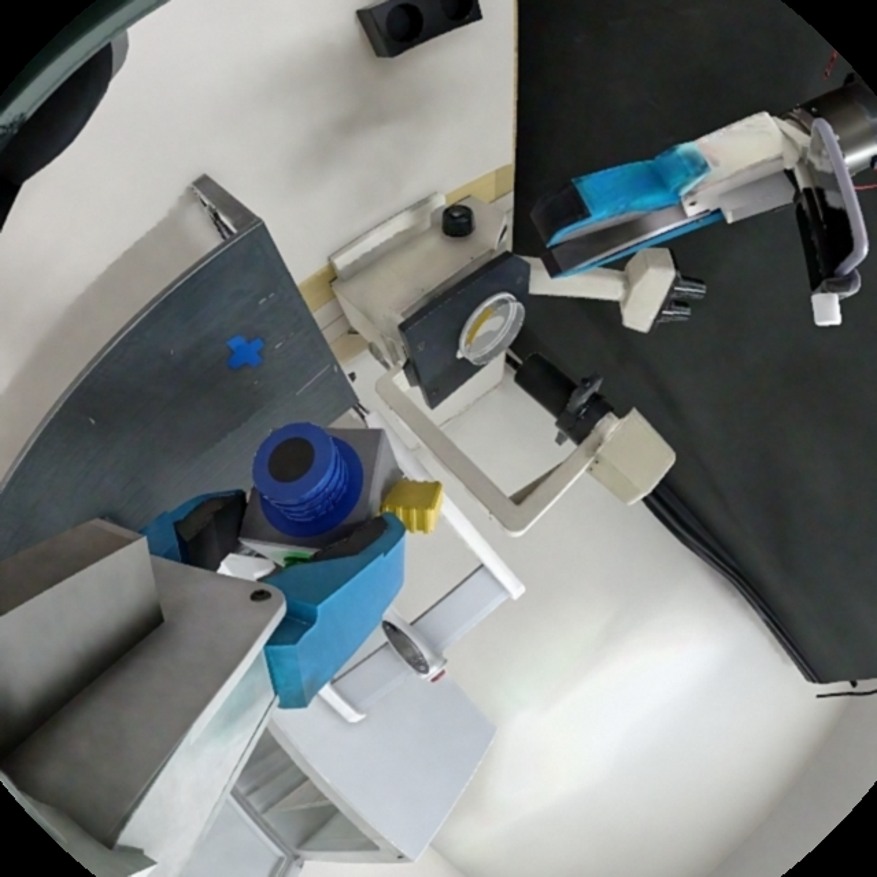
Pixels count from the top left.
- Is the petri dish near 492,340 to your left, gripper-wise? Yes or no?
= No
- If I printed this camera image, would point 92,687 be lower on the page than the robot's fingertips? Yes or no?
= Yes
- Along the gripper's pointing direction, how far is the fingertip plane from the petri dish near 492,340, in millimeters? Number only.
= 306
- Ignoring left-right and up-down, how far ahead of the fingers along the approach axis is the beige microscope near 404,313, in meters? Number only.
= 0.284
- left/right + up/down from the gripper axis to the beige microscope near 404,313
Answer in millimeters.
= left by 9, then up by 130
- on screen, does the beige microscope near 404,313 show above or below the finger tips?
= Above
